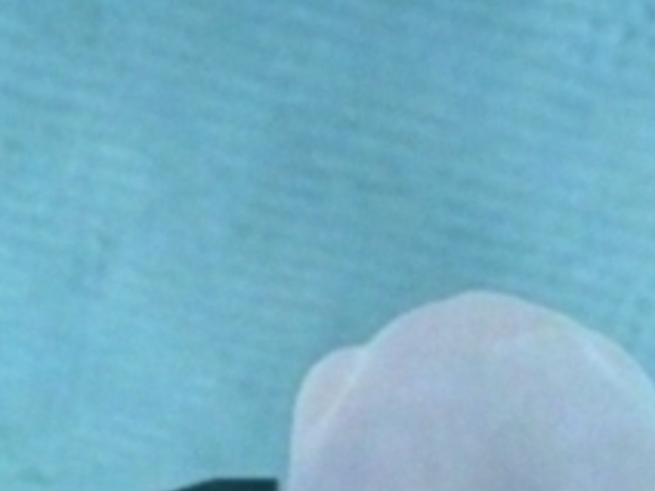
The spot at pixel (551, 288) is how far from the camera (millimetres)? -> 172
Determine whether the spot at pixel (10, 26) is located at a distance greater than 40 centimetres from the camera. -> No
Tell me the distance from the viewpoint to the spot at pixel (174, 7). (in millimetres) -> 162
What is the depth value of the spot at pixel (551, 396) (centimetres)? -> 11.4
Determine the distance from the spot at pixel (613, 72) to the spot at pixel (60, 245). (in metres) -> 0.071
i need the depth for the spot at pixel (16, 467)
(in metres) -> 0.189
